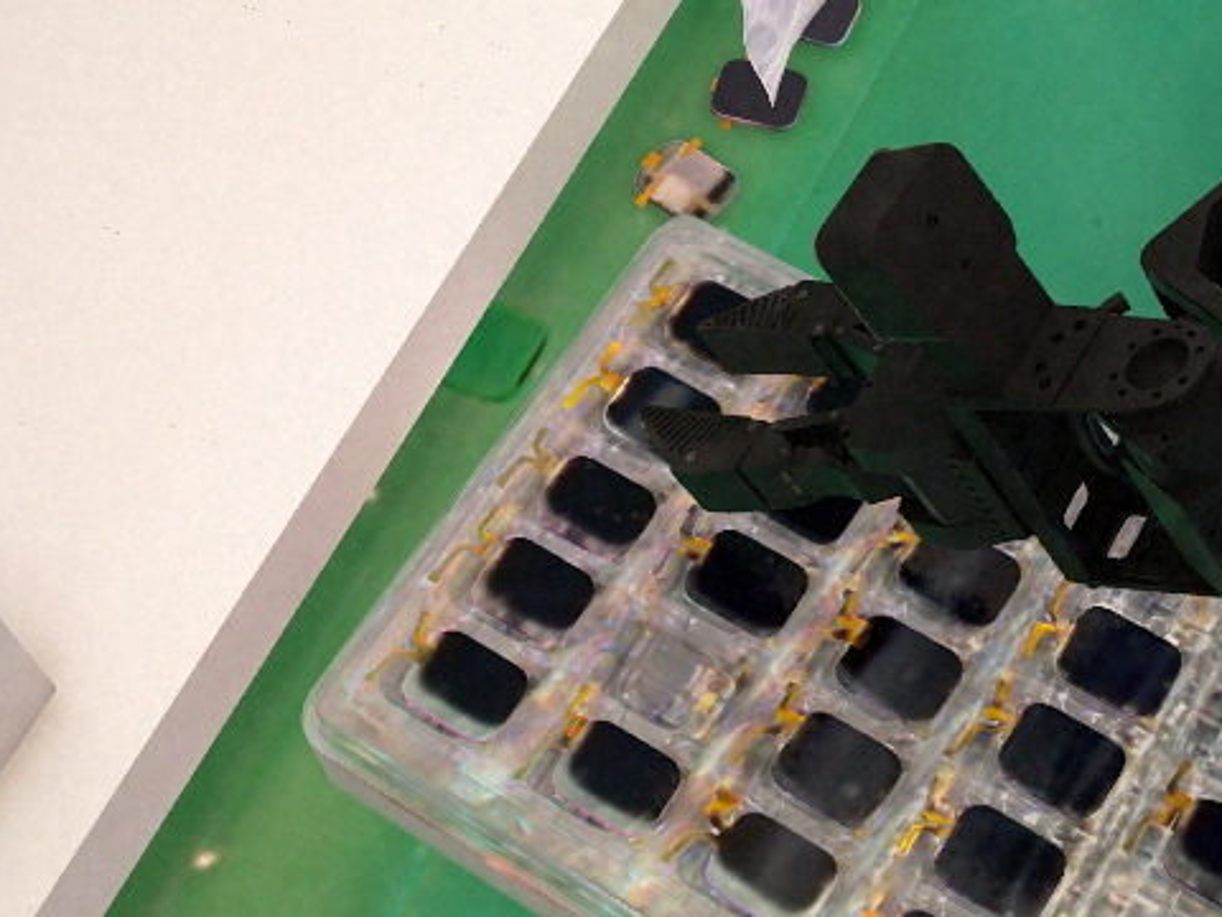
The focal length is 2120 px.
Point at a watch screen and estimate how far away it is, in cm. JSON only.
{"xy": [535, 576], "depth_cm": 87.2}
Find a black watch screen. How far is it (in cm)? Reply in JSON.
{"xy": [683, 398], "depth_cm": 90.6}
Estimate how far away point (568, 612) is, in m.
0.864
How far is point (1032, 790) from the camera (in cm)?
81.9
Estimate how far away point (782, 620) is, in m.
0.857
